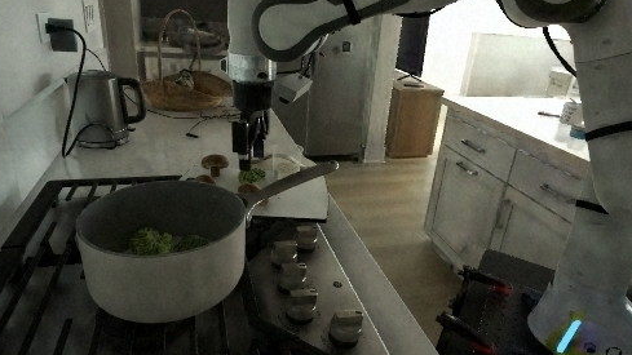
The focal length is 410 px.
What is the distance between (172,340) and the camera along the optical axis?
0.56 m

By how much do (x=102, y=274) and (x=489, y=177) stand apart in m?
1.74

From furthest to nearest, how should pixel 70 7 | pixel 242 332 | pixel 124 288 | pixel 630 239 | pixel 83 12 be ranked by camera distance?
pixel 83 12 → pixel 70 7 → pixel 630 239 → pixel 242 332 → pixel 124 288

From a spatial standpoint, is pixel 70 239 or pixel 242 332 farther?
pixel 70 239

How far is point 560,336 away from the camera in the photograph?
0.72m

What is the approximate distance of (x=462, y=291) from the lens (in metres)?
0.98

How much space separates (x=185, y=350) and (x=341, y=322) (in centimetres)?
21.1

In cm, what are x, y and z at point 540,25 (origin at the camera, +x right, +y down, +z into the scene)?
(33.4, -22.6, 60.2)

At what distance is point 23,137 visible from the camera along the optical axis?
0.87 meters

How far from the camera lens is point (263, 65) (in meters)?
0.74

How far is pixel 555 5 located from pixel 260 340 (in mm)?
589

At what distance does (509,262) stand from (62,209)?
1039 millimetres

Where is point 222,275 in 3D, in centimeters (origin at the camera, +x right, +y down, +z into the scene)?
(-11.3, 12.0, 51.2)

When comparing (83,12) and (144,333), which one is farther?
(83,12)

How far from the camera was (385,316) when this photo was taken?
612 millimetres

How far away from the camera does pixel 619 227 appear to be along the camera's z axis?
66.4 centimetres

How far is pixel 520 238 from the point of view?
1.71 metres
